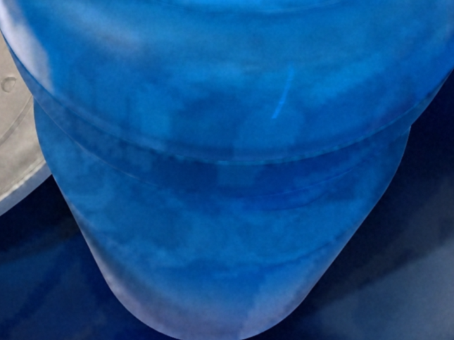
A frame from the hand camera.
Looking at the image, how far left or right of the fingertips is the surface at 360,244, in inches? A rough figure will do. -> 2 right
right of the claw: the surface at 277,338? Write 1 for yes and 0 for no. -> 1
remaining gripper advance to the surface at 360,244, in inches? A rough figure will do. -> 3
